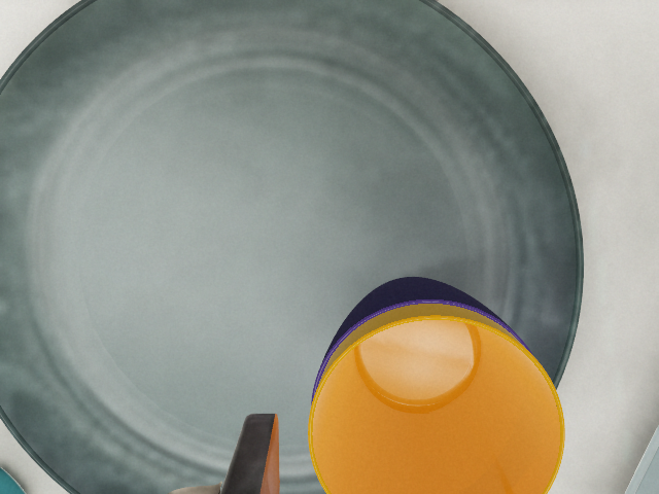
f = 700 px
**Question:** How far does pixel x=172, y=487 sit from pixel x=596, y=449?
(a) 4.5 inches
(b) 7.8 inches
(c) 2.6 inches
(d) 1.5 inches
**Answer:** b

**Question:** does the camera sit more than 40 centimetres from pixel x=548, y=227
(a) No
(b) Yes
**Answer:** a

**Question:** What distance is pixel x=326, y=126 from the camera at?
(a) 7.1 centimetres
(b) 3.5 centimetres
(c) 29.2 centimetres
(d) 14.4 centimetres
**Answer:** c

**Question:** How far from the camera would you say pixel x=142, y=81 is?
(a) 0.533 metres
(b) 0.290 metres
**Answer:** b

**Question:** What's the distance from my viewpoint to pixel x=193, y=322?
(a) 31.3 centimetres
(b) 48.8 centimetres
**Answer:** a

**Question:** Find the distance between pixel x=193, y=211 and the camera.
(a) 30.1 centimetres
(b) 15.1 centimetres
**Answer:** a

